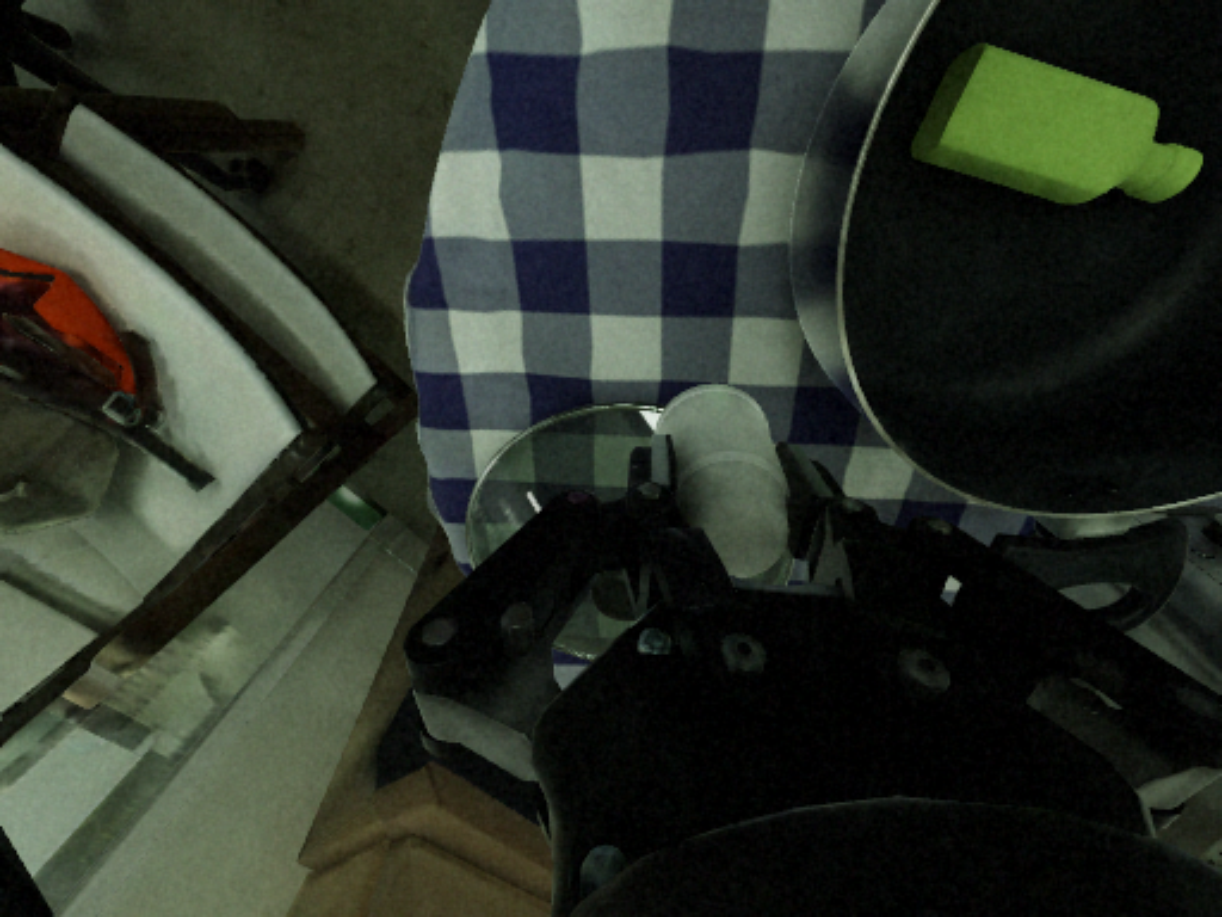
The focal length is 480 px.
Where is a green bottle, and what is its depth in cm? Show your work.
Pixel: (1046, 132)
Opposite edges: (933, 95), (1190, 181)
Span in pixels = √((1190 - 933)² + (181 - 95)²) = 271 px
Real span ≈ 12.1 cm
Depth = focal length · real span / span in pixels = 480 · 12.1 / 271 = 21.4 cm
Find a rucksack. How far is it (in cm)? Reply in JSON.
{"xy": [68, 452], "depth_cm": 50.5}
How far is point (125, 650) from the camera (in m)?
0.39
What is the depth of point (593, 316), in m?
0.29
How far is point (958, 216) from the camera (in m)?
0.25
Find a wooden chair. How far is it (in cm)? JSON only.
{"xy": [130, 177], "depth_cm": 56.0}
